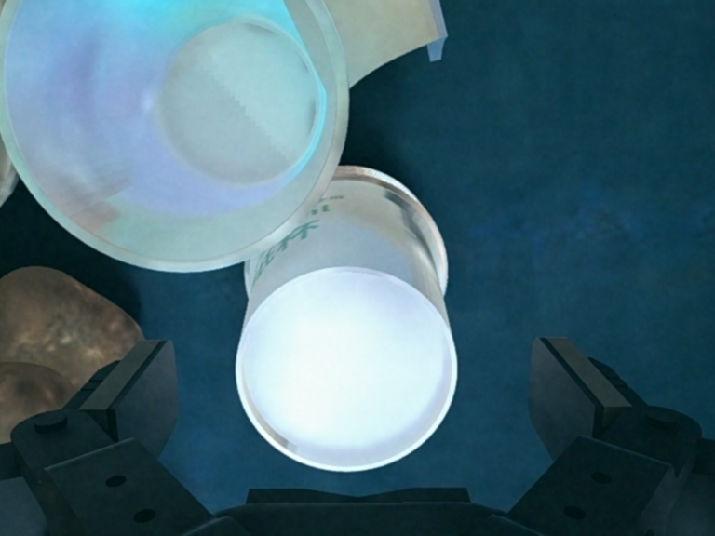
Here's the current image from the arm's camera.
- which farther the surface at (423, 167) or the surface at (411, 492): the surface at (423, 167)
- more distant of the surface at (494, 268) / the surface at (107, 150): the surface at (494, 268)
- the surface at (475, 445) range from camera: 27.4 centimeters
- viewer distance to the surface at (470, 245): 25.1 centimeters
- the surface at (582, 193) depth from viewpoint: 24.6 centimeters
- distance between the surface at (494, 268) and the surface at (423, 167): 5.1 centimeters
